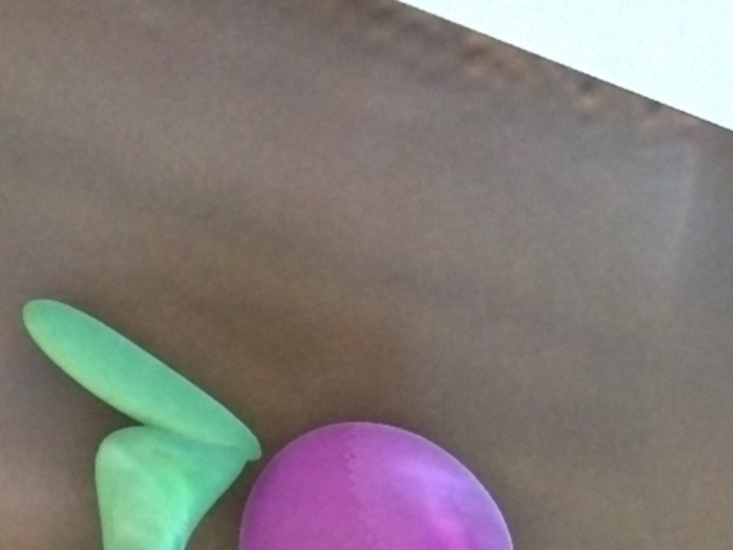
What distance separates the spot at pixel <222, 49> from the camera?
a) 410 mm b) 242 mm
b
Depth of the spot at pixel <479, 364> from the viewer?
a) 147 mm b) 428 mm c) 251 mm
c
From this vantage point, how far off is the spot at pixel <411, 340>?
a) 1179 mm b) 702 mm c) 418 mm d) 249 mm
d
How far from the camera would you say the spot at pixel <632, 179> is?
a) 254 mm b) 373 mm c) 548 mm d) 805 mm
a
Distance of the spot at pixel <632, 179> relative to the spot at pixel <222, 49>?
a) 42 mm b) 91 mm
b
How far away does the spot at pixel <591, 388> sit from the point where this was shot?
a) 54 mm b) 91 mm c) 254 mm d) 152 mm
c
From the camera, how far is the spot at pixel <649, 115>?
a) 396 mm b) 254 mm c) 619 mm
b
Say the depth of the spot at pixel <568, 85>.
a) 557 mm b) 251 mm c) 169 mm d) 374 mm
b
